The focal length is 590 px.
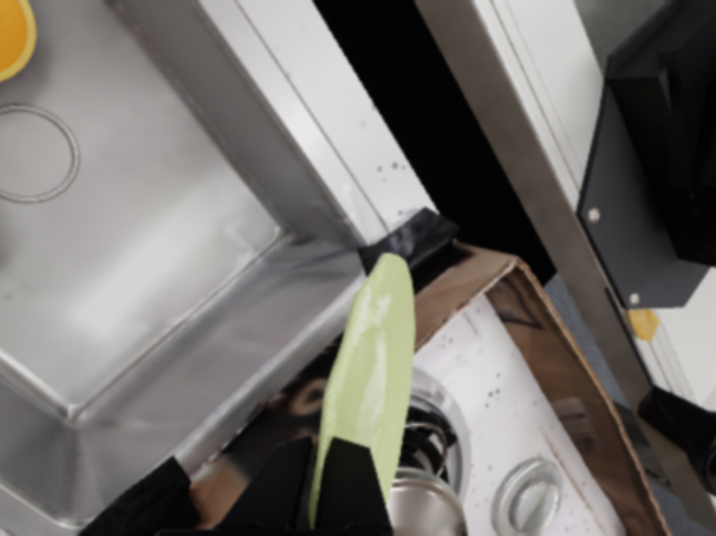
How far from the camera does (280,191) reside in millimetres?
271

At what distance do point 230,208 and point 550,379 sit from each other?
0.186 m

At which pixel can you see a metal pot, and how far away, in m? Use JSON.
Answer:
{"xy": [406, 471], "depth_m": 0.224}

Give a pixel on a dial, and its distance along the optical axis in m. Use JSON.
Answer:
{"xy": [534, 516], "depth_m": 0.322}

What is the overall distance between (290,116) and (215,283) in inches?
4.16

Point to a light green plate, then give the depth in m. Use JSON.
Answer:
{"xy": [381, 360], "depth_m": 0.175}

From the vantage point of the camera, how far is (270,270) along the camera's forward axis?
290 mm

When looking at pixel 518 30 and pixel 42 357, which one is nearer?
pixel 518 30

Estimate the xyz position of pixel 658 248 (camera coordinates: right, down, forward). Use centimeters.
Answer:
(15.8, -1.0, 30.7)

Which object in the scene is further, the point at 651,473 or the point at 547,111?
the point at 651,473

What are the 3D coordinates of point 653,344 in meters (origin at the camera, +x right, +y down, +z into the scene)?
(0.168, 0.043, 0.331)

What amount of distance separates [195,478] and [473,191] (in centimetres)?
34.9

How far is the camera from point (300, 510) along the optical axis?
111 millimetres

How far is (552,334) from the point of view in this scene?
0.266 metres

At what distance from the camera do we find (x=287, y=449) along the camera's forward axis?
13.0 centimetres

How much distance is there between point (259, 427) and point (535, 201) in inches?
6.84

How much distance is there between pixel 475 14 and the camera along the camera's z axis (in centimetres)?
23.1

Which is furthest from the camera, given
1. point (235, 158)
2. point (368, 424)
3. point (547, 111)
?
point (235, 158)

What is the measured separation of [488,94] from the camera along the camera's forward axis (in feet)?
0.862

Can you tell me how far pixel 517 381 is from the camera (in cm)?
31.0
